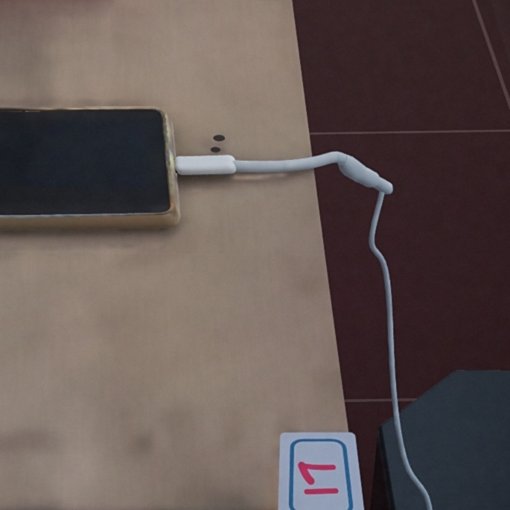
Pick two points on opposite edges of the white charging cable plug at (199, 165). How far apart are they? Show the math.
Real size: about 2.5 cm
Opposite edges: (174, 166), (234, 164)
Size in pixels = sqrt((234 - 174)^2 + (166 - 164)^2) = 60 px
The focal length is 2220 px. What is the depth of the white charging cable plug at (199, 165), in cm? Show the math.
Distance from the camera = focal length * real size / size in pixels = 2220 * 2.5 / 60 = 92.5 cm
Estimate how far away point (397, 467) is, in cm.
151.0
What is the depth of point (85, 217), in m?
0.870
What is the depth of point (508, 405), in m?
1.562
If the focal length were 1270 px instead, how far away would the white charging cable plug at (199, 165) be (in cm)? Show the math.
Distance from the camera = focal length * real size / size in pixels = 1270 * 2.5 / 60 = 52.9 cm
